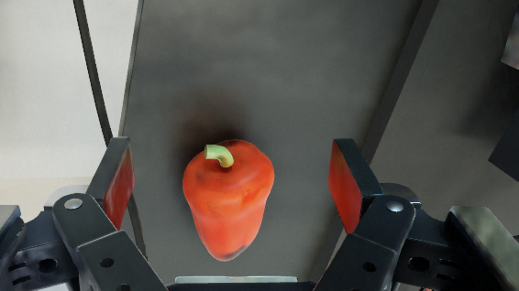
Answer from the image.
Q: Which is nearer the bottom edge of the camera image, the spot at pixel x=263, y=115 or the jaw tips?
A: the jaw tips
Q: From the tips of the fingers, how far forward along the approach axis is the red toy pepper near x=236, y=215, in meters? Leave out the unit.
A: 0.034
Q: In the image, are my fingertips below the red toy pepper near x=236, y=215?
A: no
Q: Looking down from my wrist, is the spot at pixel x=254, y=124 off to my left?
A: no
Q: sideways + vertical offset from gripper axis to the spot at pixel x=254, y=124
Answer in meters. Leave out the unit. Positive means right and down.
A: 0.015, 0.033
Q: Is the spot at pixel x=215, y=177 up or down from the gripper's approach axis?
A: down
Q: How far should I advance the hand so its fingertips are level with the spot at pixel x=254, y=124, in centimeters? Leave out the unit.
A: 8.7
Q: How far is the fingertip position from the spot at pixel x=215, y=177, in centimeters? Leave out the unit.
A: 6.2
